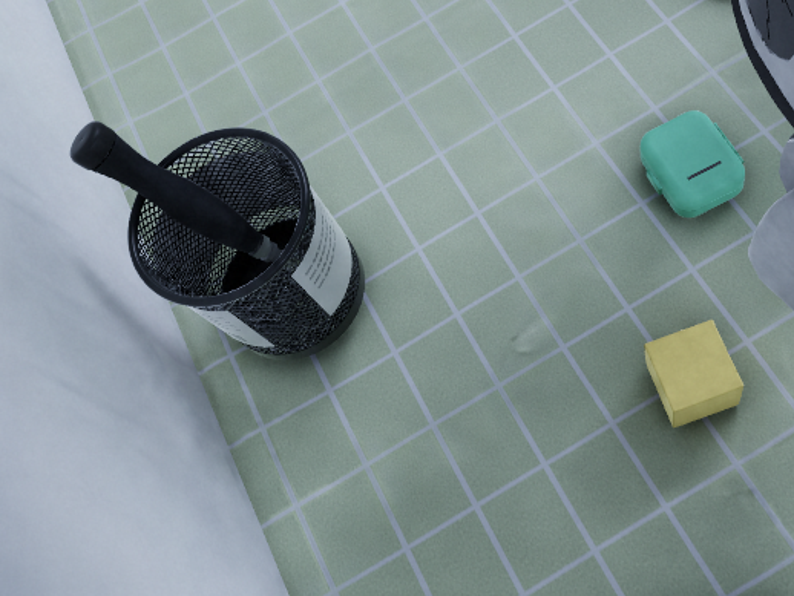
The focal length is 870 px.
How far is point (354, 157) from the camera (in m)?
0.517
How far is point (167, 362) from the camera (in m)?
0.446
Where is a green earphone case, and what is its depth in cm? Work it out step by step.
Pixel: (708, 158)
Edge pixels: (664, 122), (719, 205)
Size in the image = √((719 - 664)² + (205 - 122)²) = 100 px
True size ≈ 5.3 cm
Depth = focal length × true size / size in the image = 870 × 5.3 / 100 = 46.1 cm
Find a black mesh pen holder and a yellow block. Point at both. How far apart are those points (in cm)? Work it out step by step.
Black mesh pen holder: at (247, 288), depth ≈ 38.1 cm
Yellow block: at (693, 360), depth ≈ 39.6 cm
Offset in the image plane ≈ 20.2 cm
Depth offset = 39.6 - 38.1 = 1.5 cm
Total distance = √(offset in the image plane² + depth offset²) = √(20.2² + 1.5²) = 20.3 cm
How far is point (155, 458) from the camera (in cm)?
36.8
